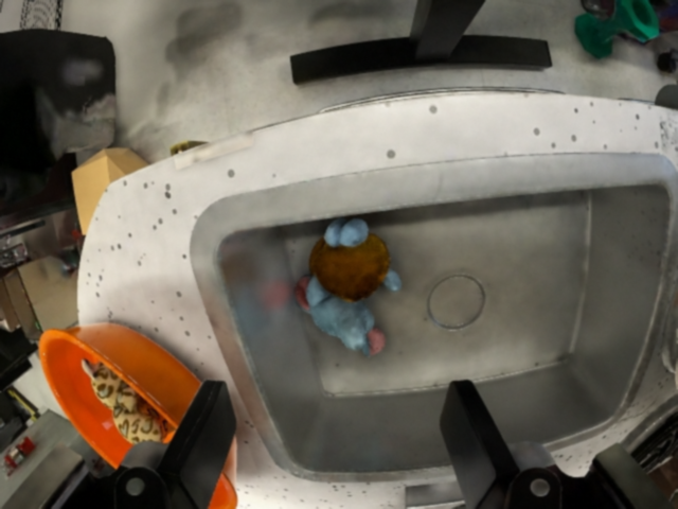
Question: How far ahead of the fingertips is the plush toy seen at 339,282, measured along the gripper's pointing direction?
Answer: Around 6.8 cm.

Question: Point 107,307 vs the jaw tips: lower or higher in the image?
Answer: Higher.

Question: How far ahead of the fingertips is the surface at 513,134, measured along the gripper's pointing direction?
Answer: Around 2.6 cm.

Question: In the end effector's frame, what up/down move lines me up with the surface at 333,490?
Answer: Down 14.1 cm.

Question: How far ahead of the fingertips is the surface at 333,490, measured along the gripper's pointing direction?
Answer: Around 3.9 cm.

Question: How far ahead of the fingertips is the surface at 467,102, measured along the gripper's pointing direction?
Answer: Around 2.8 cm.

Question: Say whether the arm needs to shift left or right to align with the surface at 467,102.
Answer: Right.

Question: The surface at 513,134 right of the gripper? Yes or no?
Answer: Yes.

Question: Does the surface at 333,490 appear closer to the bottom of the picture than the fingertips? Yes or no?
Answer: Yes.

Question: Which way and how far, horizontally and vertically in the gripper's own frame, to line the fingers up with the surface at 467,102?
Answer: Right 4.7 cm, up 9.5 cm.

